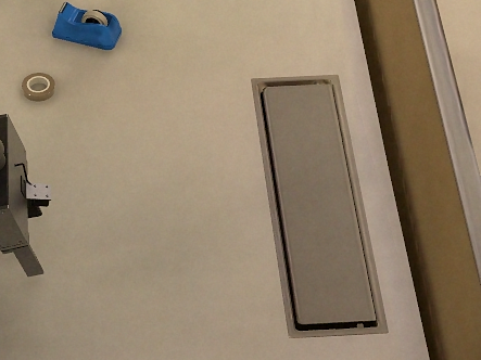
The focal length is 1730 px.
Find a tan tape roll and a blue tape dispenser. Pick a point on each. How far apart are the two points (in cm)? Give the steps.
Tan tape roll: pixel (26, 86), depth ≈ 270.4 cm
Blue tape dispenser: pixel (77, 33), depth ≈ 277.3 cm
Gap in the image plane ≈ 11.7 cm
Depth gap = 277.3 - 270.4 = 6.9 cm
Straight-line distance = sqrt(gap in the image plane^2 + depth gap^2) = sqrt(11.7^2 + 6.9^2) = 13.6 cm
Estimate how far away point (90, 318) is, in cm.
241.4
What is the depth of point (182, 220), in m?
2.533
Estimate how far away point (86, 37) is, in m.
2.771
